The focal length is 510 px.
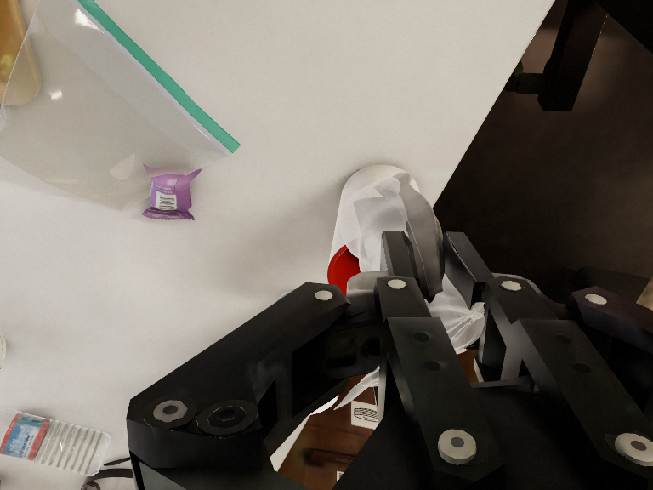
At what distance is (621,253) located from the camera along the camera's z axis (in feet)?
5.472

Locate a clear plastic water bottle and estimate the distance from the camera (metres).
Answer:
(47, 445), 0.739 metres

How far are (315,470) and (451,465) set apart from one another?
1.096 meters

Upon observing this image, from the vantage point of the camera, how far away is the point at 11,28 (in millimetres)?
383

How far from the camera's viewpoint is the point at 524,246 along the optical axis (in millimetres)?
1660

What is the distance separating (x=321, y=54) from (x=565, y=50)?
855mm

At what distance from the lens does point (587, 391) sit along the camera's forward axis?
0.085 meters

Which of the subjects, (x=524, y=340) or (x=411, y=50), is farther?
(x=411, y=50)

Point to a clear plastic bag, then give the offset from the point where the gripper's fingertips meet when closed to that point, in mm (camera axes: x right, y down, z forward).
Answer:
(109, 146), offset (-211, -86, 250)

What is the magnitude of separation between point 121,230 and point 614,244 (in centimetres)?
159.1

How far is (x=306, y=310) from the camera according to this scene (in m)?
0.115

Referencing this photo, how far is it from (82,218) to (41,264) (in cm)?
9.4

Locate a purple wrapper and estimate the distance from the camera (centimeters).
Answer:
(171, 202), 48.3 centimeters

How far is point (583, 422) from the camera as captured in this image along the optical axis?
0.079 metres

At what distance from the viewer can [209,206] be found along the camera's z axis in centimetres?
50.0

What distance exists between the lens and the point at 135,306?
603 mm

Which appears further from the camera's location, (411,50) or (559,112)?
(559,112)

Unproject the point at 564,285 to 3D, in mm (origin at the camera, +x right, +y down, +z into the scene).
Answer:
(769, 131, 1659)

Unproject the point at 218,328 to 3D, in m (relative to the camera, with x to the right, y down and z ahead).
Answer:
(-0.131, 0.102, 0.626)

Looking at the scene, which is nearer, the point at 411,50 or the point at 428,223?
the point at 428,223
